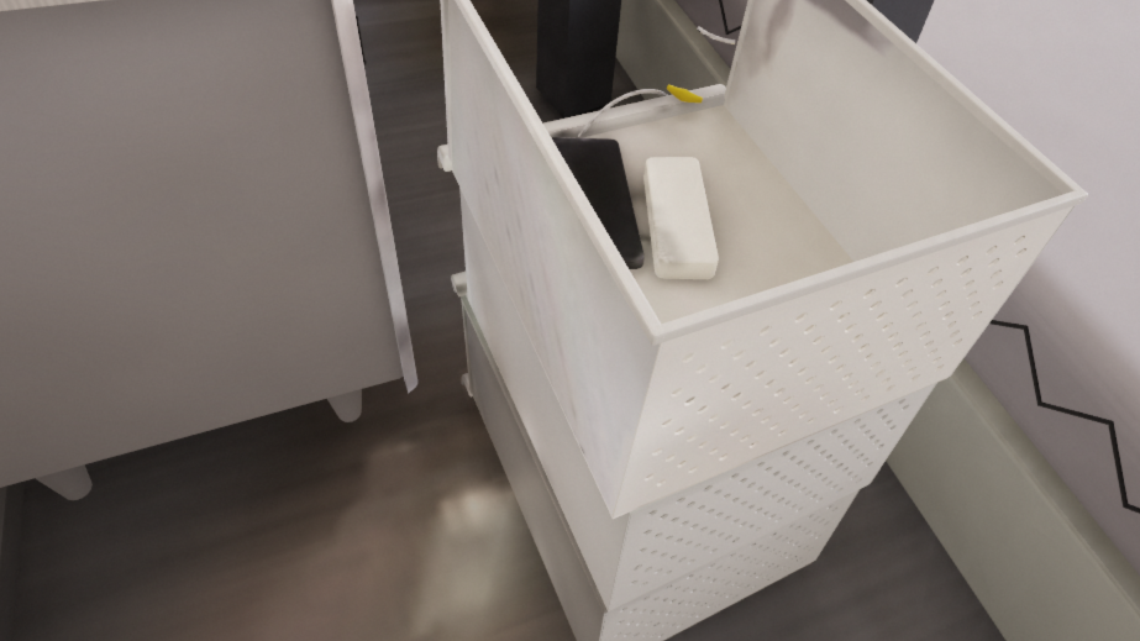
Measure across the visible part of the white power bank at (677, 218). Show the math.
True size ~ 5.8 cm
Endpoints: (648, 222), (709, 214)
Apparent size = sqrt((709 - 648)**2 + (222 - 214)**2) = 62 px
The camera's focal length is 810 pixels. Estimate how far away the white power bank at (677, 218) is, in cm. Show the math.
Depth = focal length * true size / apparent size = 810 * 5.8 / 62 = 75.8 cm
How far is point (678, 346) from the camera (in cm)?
44.6
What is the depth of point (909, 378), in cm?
65.6
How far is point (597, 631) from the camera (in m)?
0.82
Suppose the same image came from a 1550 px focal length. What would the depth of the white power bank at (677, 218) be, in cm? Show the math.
Depth = focal length * true size / apparent size = 1550 * 5.8 / 62 = 145.0 cm
